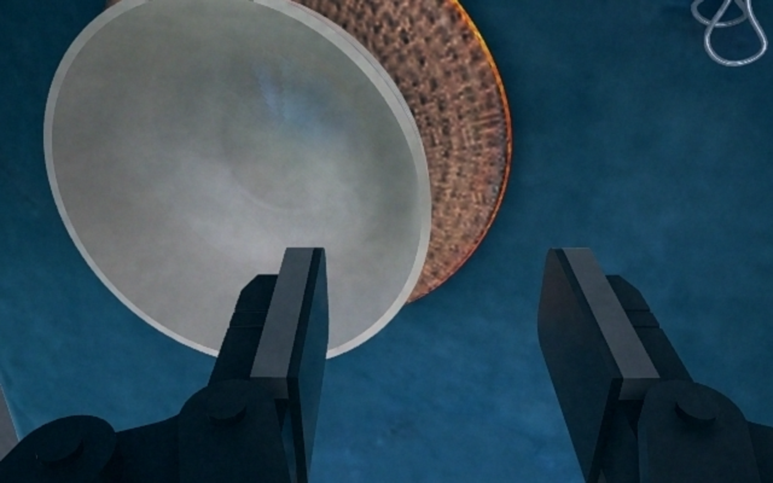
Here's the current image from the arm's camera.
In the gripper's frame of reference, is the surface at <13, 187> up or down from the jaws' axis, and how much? Down by 2 in.
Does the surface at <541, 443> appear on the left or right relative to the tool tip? Right.
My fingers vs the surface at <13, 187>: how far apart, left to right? Left by 7 in.
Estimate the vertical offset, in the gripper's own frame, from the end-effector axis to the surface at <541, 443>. Down by 6 in.
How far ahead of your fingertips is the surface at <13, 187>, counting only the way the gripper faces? 6 in.
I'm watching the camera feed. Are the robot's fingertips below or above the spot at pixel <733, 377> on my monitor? Above.
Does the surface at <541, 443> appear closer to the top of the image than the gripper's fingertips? No.
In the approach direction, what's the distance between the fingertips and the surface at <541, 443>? 4 in.
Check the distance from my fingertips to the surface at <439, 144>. 4 in.
